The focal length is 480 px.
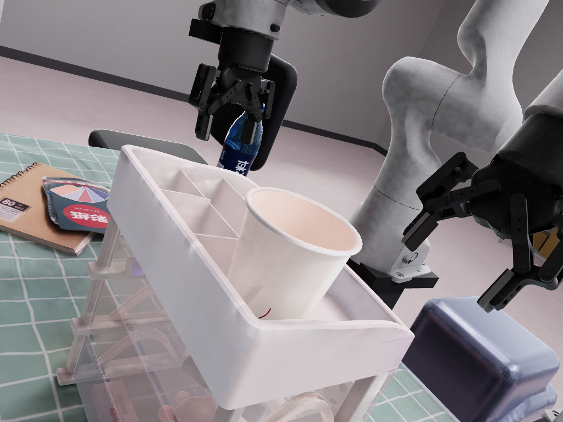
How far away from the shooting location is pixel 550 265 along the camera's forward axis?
14.88 inches

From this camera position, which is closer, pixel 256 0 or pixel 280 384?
pixel 280 384

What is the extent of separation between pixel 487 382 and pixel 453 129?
0.429 m

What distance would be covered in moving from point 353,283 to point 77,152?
28.45 inches

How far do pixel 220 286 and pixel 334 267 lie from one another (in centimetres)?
6.5

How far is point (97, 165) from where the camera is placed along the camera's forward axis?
90.4cm

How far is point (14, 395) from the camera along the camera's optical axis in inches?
16.67

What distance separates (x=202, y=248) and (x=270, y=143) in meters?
1.504

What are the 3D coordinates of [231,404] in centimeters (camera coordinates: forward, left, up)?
(25.2, 2.6, -10.1)

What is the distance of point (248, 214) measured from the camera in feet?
0.903

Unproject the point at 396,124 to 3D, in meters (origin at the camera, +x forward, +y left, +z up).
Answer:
(0.882, -0.211, 0.159)

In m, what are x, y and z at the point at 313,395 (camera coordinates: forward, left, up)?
(0.318, -0.021, -0.122)

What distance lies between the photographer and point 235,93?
2.306 ft

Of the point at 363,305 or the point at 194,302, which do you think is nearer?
the point at 194,302

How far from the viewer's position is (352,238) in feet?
0.981

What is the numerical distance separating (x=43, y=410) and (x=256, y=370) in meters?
0.278

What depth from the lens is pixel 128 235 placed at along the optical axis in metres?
0.356

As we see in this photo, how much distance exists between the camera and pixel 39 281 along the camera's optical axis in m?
0.566

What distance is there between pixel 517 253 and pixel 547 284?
1.27 inches

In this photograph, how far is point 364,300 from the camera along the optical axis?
14.81 inches

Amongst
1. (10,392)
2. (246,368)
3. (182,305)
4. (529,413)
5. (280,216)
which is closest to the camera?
(246,368)

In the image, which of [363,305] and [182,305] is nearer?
[182,305]

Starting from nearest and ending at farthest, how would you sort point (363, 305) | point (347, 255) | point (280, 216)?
point (347, 255)
point (280, 216)
point (363, 305)
